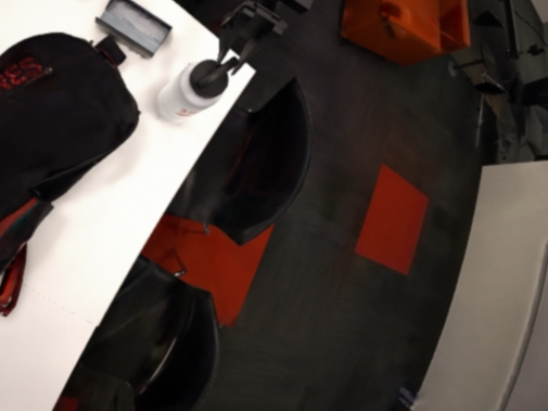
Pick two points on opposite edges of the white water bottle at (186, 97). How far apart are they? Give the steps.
Physical span ~ 8.4 cm
Edge pixels: (172, 79), (198, 112)
Span in pixels = sqrt((198 - 172)**2 + (112 - 79)**2) = 42 px
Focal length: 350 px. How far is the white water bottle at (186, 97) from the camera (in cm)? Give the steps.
Depth = focal length * physical span / span in pixels = 350 * 8.4 / 42 = 70.0 cm
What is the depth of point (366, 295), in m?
2.093
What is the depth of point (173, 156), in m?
0.803
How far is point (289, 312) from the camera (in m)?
1.786
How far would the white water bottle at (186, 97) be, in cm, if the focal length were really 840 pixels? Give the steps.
Depth = focal length * physical span / span in pixels = 840 * 8.4 / 42 = 168.0 cm
